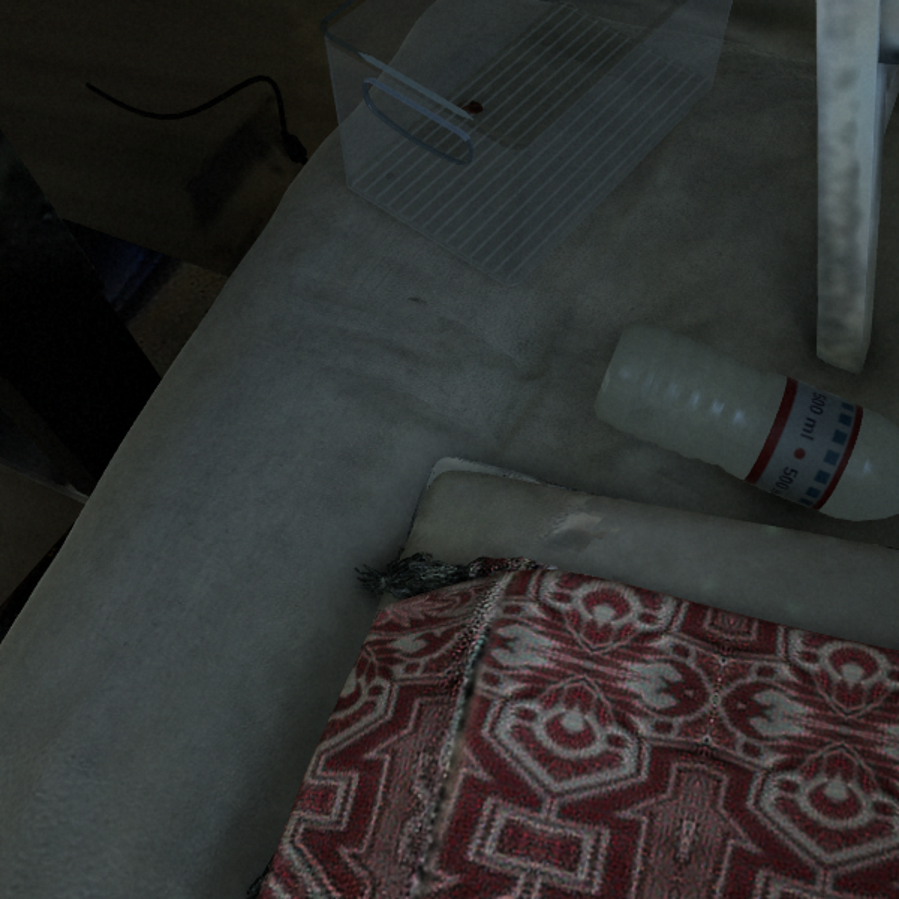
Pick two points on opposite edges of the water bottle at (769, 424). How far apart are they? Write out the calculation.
Real size ≈ 6.3 cm
Edges: (746, 482), (789, 376)
Size in pixels = sqrt((789 - 746)^2 + (482 - 376)^2) = 114 px
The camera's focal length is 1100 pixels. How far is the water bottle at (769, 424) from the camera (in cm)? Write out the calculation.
Distance from the camera = focal length * real size / size in pixels = 1100 * 6.3 / 114 = 60.8 cm
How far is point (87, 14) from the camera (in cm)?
166.5
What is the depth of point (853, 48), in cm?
51.4
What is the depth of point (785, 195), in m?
0.73
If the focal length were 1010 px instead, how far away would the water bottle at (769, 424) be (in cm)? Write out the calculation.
Distance from the camera = focal length * real size / size in pixels = 1010 * 6.3 / 114 = 55.8 cm
